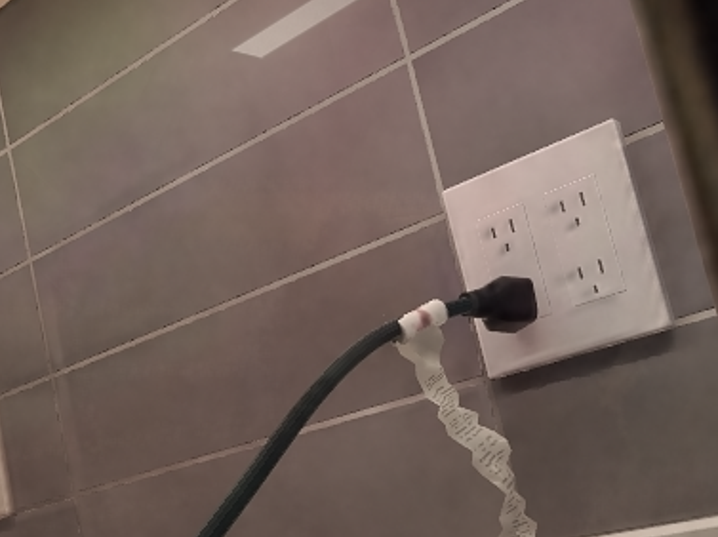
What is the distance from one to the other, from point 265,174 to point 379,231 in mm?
112

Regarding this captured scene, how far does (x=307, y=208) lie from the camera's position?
710 millimetres

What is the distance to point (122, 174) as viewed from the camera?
840 mm

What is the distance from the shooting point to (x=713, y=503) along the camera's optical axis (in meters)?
0.52

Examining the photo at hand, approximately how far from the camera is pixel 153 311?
81.6cm

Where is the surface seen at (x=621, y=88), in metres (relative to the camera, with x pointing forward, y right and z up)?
(0.559, 0.143, 0.098)

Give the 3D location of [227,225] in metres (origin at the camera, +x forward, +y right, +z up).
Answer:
(0.762, -0.094, 0.030)

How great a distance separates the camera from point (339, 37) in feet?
2.27

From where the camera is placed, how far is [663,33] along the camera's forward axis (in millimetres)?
111

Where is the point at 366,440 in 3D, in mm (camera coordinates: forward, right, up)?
(675, 5, -113)

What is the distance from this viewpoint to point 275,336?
730mm

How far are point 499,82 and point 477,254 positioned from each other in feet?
0.33

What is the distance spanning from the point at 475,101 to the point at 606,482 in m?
0.24

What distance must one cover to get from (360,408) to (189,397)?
0.17 m

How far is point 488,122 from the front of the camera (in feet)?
2.02

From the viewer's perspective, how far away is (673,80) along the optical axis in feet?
0.36
